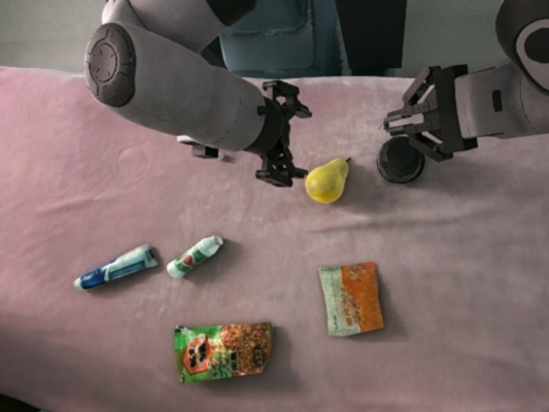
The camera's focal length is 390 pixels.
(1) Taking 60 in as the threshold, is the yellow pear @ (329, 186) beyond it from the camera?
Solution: Nope
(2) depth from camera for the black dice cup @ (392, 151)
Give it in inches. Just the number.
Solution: 25.1
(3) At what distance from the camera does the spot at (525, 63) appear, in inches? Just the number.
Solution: 12.8
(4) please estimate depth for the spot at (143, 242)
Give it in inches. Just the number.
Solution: 32.7
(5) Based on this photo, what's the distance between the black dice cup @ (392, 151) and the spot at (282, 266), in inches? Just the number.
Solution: 11.4
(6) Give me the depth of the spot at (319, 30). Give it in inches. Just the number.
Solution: 39.0
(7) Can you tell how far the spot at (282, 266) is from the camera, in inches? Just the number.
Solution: 29.2
